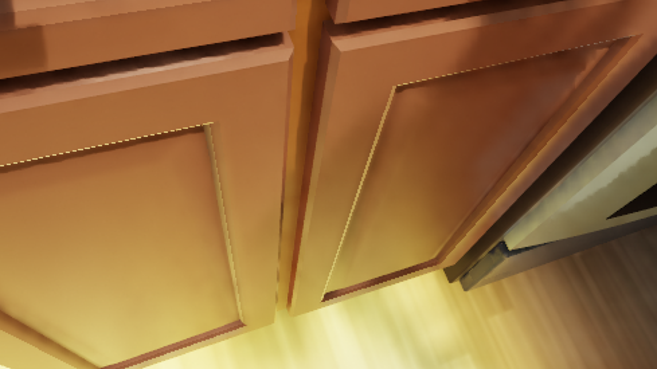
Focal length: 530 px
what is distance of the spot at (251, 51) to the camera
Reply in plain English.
That's 261 millimetres.
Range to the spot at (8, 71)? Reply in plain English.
That's 217 millimetres.
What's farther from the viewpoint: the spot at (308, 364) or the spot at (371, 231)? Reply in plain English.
The spot at (308, 364) lies farther out.
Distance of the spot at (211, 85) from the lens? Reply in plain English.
Roughly 264 millimetres.
